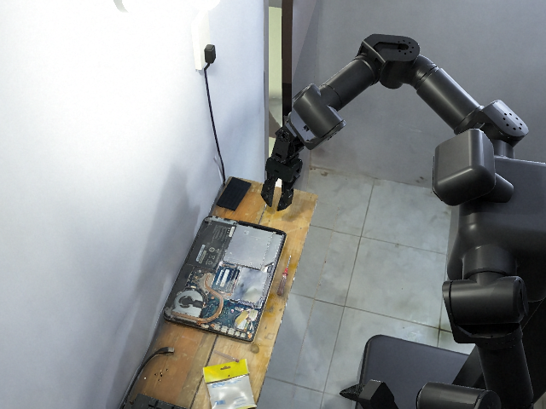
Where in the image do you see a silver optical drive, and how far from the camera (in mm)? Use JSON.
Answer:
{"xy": [248, 247], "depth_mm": 1521}

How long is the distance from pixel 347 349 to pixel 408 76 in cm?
151.4

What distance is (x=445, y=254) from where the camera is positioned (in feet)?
9.649

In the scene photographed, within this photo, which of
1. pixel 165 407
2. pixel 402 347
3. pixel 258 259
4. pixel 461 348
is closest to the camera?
pixel 165 407

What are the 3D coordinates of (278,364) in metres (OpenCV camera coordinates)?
(0.025, 0.707, 2.525)

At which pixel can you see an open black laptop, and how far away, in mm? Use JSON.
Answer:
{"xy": [235, 319], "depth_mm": 1385}

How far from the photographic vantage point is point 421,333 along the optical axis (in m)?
2.631

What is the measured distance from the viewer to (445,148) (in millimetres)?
1182

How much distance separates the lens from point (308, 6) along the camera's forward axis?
85.28 inches

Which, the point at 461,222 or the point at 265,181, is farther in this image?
the point at 265,181

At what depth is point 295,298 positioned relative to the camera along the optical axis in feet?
9.042

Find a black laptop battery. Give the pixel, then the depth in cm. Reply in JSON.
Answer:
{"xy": [218, 239], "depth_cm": 153.7}

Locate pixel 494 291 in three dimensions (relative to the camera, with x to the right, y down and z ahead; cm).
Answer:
(40.8, 16.1, 105.3)

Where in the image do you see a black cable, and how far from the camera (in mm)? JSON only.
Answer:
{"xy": [148, 360], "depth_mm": 1326}

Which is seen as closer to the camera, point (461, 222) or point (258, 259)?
point (461, 222)

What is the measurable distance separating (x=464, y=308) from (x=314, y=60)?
1851 millimetres

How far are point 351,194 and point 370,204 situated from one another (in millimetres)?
125

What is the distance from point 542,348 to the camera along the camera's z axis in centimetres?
143.2

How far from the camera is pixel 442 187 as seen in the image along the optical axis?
1128 mm

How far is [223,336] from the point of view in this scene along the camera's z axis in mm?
1375

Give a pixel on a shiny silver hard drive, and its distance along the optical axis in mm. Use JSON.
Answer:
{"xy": [251, 282], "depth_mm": 1454}

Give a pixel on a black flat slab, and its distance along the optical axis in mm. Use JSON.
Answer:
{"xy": [231, 196], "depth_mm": 1658}

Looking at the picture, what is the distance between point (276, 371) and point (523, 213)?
1614mm
